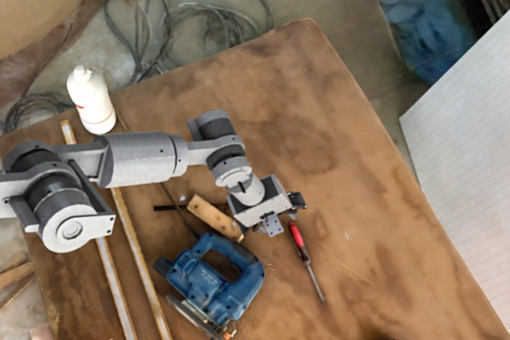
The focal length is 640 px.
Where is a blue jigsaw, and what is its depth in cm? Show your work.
Pixel: (216, 304)
Edge pixels: (155, 270), (243, 312)
Size in the image = √((243 - 155)² + (312 - 270)²) = 98 px
True size ≈ 20.0 cm
Depth = focal length × true size / size in the image = 640 × 20.0 / 98 = 130.6 cm
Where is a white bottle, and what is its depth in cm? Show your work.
Pixel: (90, 113)
Edge pixels: (76, 106), (108, 95)
Size in the image = √((108 - 76)² + (106 - 95)²) = 34 px
True size ≈ 7.3 cm
Depth = focal length × true size / size in the image = 640 × 7.3 / 34 = 137.4 cm
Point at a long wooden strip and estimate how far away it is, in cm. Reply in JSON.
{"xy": [134, 245], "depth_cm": 134.5}
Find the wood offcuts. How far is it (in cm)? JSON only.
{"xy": [2, 280], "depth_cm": 222.7}
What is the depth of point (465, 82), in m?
2.072
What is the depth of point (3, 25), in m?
2.458
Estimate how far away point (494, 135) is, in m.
1.949
